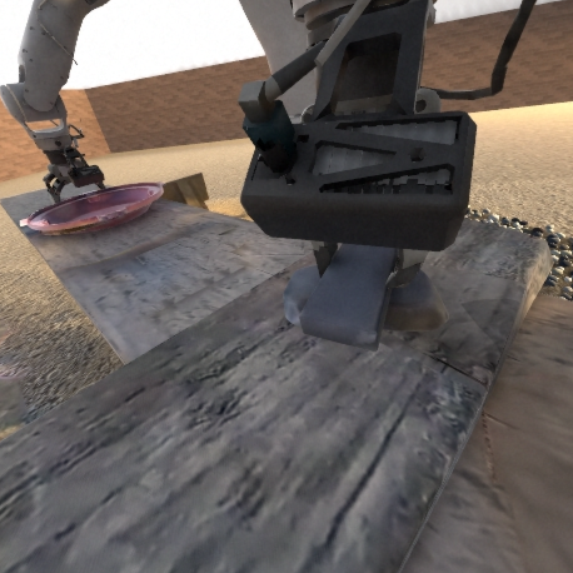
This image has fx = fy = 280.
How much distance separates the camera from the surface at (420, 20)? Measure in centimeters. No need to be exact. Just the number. 9
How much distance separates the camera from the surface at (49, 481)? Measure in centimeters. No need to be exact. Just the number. 16
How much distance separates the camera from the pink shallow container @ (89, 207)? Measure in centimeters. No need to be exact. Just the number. 77
